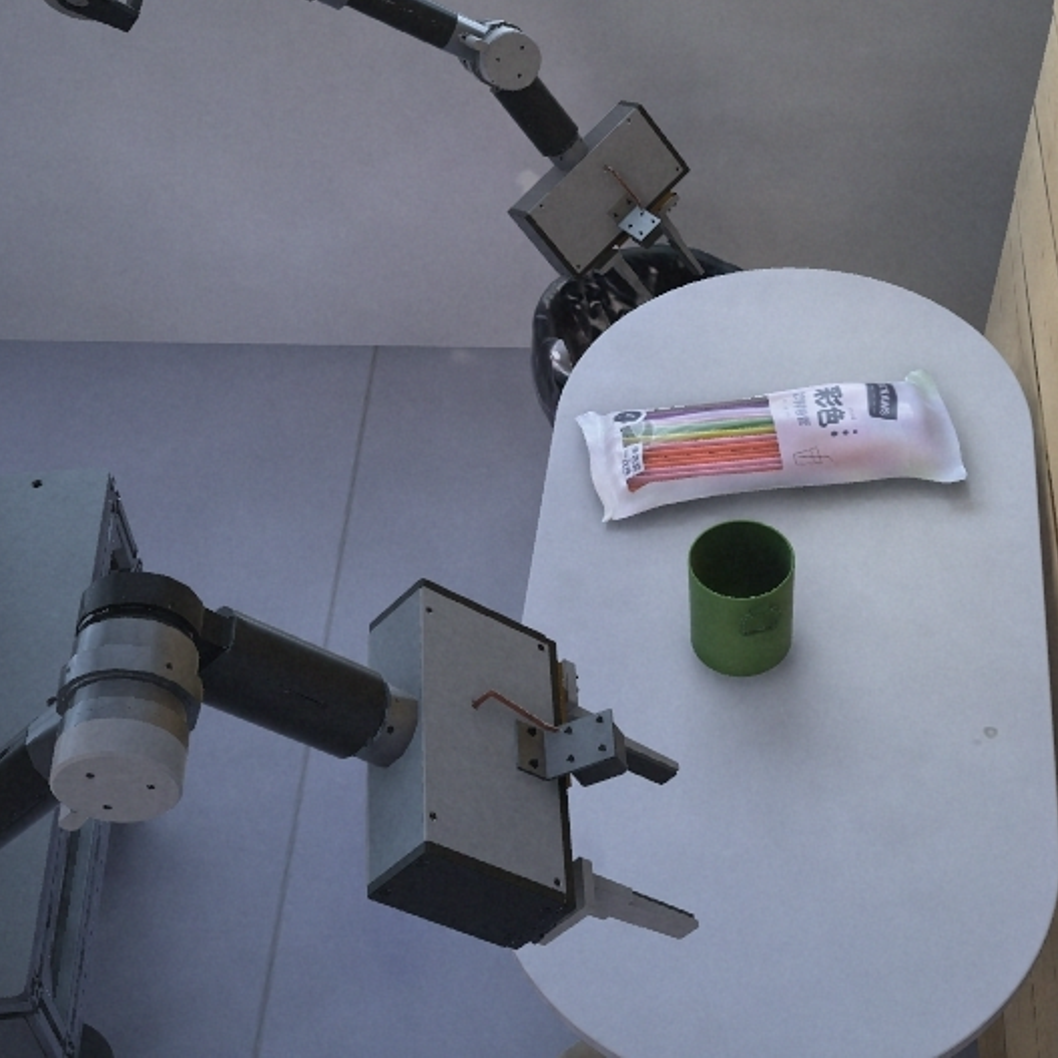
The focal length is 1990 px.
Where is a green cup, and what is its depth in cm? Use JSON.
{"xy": [749, 553], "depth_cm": 148.0}
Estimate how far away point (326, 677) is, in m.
0.857
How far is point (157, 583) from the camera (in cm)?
81.4
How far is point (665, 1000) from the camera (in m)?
1.292
